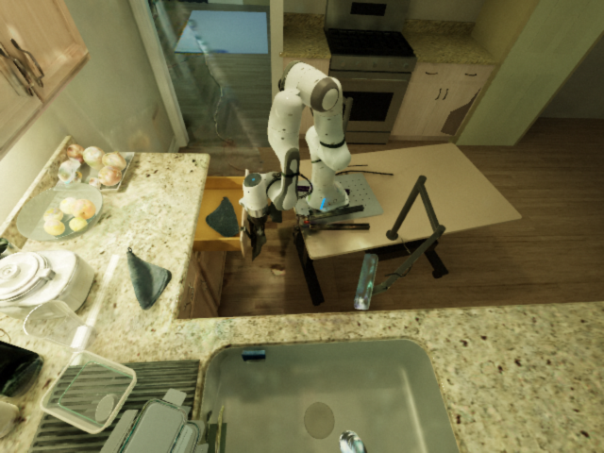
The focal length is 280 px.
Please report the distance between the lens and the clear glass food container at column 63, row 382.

around 0.81 m

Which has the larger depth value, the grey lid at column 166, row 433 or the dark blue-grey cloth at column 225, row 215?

the dark blue-grey cloth

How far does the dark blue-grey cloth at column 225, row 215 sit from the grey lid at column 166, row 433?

around 0.93 m

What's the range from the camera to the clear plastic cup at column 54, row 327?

around 0.86 m

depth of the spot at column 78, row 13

around 1.48 m

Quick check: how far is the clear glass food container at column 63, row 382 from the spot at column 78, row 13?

around 1.76 m

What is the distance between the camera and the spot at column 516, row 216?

around 1.56 m

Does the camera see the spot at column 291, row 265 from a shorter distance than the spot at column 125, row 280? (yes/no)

no

